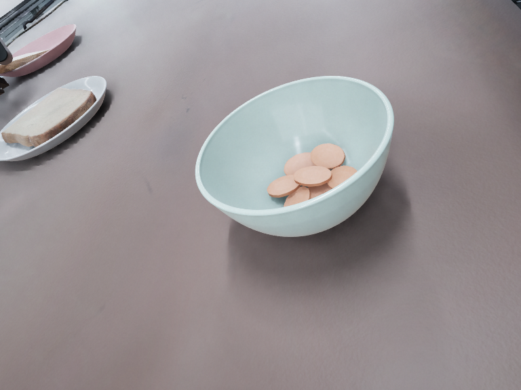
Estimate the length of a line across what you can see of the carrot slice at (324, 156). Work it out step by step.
Physical size ≈ 2.5 cm
Edge pixels: (310, 156), (345, 156)
Size in the image = 345 - 310 = 35 px
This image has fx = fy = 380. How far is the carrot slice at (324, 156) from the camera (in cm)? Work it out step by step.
Depth = focal length * physical size / size in the image = 380 * 2.5 / 35 = 27.1 cm
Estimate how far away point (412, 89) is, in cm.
31.0
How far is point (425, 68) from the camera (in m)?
0.32
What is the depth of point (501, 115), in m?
0.26
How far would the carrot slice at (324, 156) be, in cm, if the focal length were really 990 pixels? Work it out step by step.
Depth = focal length * physical size / size in the image = 990 * 2.5 / 35 = 70.7 cm
